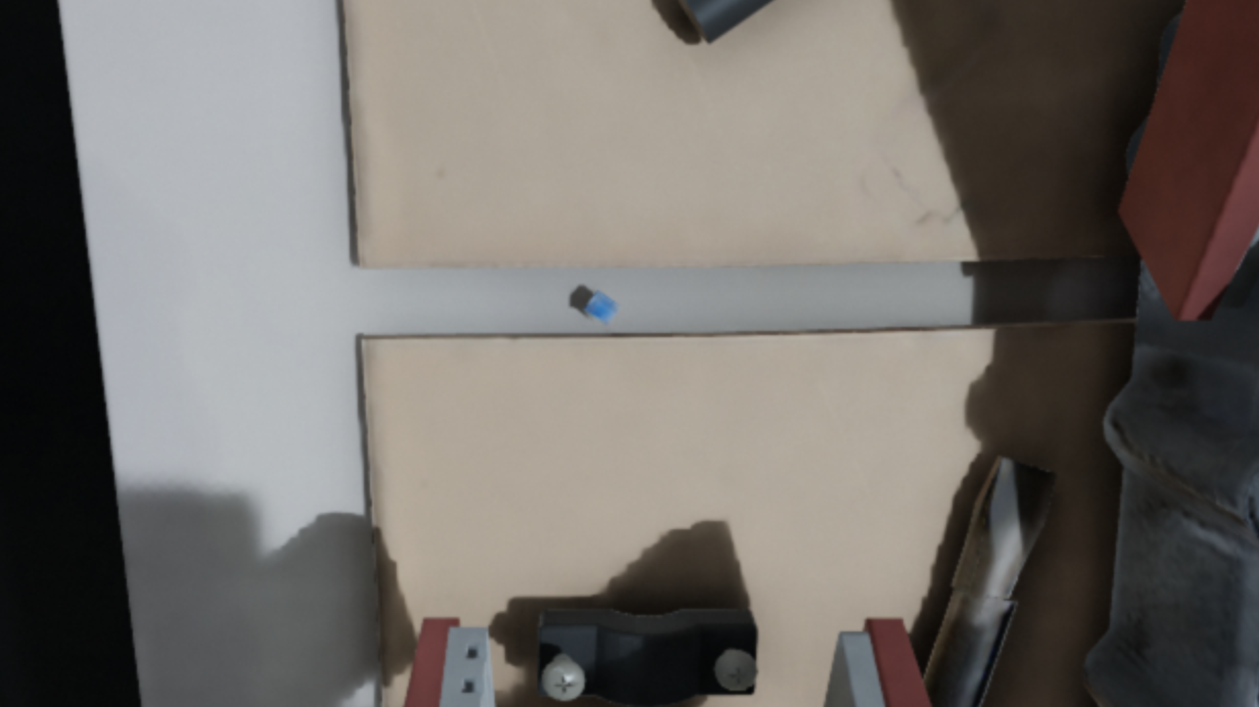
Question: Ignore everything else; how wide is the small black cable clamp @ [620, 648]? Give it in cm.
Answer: 1.1

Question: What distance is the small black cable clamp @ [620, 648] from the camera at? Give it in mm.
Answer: 143

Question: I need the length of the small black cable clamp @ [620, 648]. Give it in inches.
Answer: 1.1

